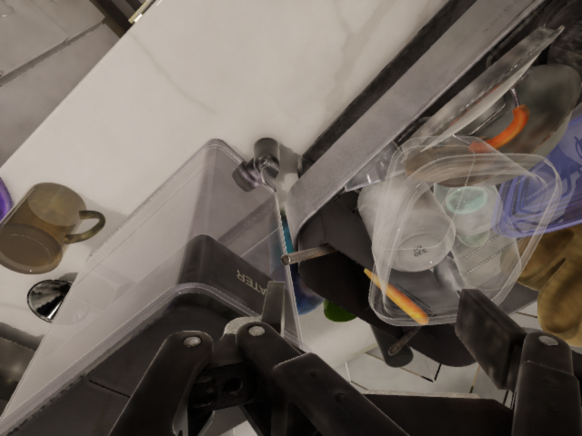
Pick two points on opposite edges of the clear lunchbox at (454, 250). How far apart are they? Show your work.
Real size ≈ 15.0 cm
Opposite edges: (434, 324), (485, 142)
Size in the image = √((485 − 434)² + (324 − 142)²) = 189 px
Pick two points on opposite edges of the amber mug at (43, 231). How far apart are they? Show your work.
Real size ≈ 7.3 cm
Opposite edges: (13, 206), (66, 251)
Size in the image = √((66 − 13)² + (251 − 206)²) = 70 px
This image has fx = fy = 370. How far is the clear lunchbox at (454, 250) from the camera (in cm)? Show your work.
Distance from the camera = focal length × real size ÷ size in the image = 370 × 15.0 ÷ 189 = 29.4 cm
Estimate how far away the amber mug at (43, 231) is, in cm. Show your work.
Distance from the camera = focal length × real size ÷ size in the image = 370 × 7.3 ÷ 70 = 38.6 cm
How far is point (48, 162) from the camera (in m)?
0.42
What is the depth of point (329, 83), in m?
0.40
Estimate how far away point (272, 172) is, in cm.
39.2
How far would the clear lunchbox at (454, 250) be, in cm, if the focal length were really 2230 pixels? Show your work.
Distance from the camera = focal length × real size ÷ size in the image = 2230 × 15.0 ÷ 189 = 177.0 cm
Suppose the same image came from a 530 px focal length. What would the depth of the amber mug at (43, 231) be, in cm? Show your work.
Distance from the camera = focal length × real size ÷ size in the image = 530 × 7.3 ÷ 70 = 55.3 cm
